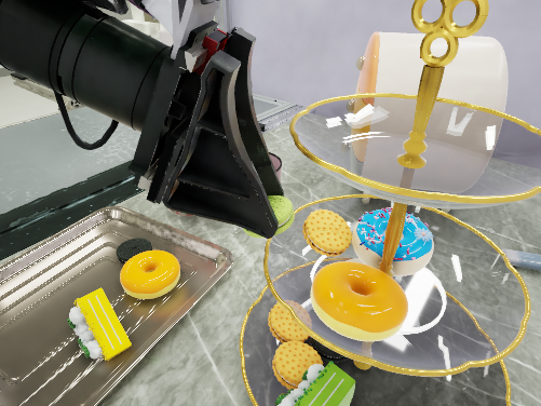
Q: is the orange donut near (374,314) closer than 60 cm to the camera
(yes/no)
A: yes
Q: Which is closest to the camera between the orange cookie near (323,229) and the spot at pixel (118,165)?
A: the orange cookie near (323,229)
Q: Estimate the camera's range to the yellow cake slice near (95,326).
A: around 37.1 cm
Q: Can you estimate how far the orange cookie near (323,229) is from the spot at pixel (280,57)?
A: around 81.6 cm
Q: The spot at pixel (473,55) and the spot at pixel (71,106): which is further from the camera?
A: the spot at pixel (71,106)
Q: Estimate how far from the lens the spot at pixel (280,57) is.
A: around 103.1 cm
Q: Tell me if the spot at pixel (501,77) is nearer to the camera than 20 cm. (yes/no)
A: no
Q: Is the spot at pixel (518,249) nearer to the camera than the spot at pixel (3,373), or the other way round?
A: the spot at pixel (3,373)
